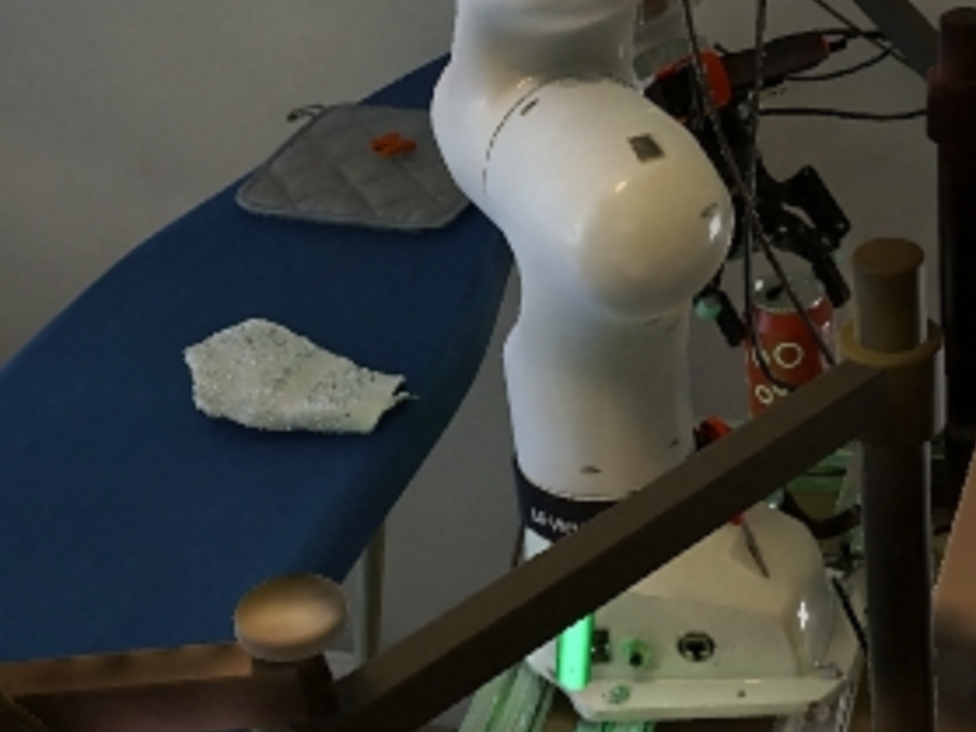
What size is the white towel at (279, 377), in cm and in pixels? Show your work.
True size: about 15.8 cm
Edges: (181, 354), (394, 405)
Size in the image = sqrt((394 - 181)^2 + (405 - 354)^2) = 219 px
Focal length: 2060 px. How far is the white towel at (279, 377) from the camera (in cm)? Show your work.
Depth = focal length * true size / size in the image = 2060 * 15.8 / 219 = 148.6 cm
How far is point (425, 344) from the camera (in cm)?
158.7
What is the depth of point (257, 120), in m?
2.170
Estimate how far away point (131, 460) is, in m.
1.490
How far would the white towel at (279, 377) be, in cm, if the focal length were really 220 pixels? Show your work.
Depth = focal length * true size / size in the image = 220 * 15.8 / 219 = 15.9 cm
